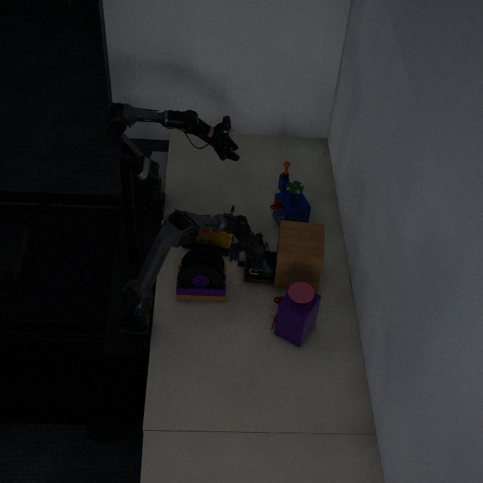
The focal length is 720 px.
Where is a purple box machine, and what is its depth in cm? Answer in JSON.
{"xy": [300, 305], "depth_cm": 230.3}
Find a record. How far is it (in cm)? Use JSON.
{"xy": [204, 272], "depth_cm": 242.9}
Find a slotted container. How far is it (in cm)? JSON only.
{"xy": [186, 294], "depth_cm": 247.7}
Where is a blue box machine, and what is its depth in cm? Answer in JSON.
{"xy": [290, 209], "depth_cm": 266.2}
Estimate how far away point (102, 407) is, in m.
2.79
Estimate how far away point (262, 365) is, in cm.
234.0
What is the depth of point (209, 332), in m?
2.42
